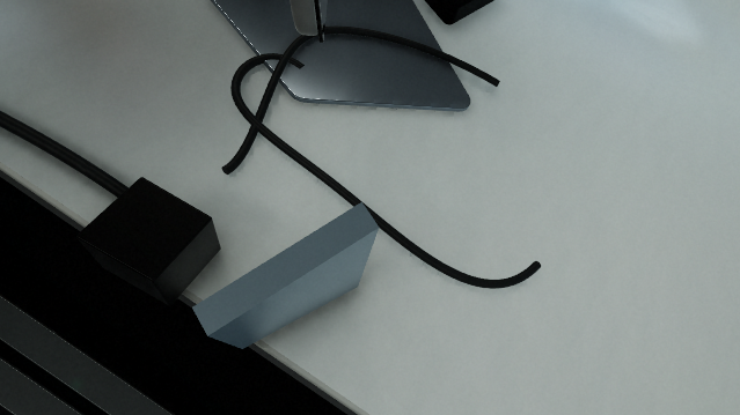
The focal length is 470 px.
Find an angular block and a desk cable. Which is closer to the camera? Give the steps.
Angular block: pixel (255, 312), depth ≈ 22.5 cm
Desk cable: pixel (44, 146), depth ≈ 27.4 cm
Compare the depths: 22.5 < 27.4
Closer to the camera: angular block
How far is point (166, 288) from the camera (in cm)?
24.5
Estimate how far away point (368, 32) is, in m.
0.39
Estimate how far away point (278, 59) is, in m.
0.35
